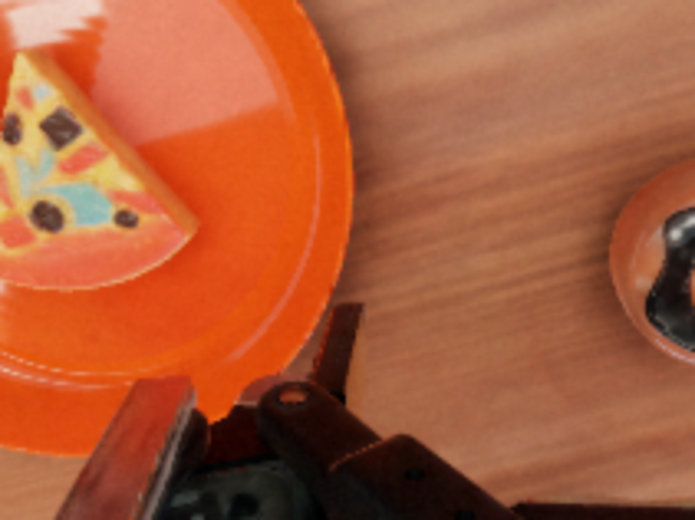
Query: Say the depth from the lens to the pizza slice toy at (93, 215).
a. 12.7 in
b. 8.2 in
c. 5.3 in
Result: b
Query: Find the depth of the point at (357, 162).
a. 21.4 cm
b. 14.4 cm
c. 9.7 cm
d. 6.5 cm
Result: a
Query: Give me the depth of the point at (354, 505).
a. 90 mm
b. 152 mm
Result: a
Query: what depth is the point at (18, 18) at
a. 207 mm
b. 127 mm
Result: a
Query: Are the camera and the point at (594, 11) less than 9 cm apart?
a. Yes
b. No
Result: b
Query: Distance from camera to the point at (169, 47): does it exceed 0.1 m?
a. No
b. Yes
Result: b
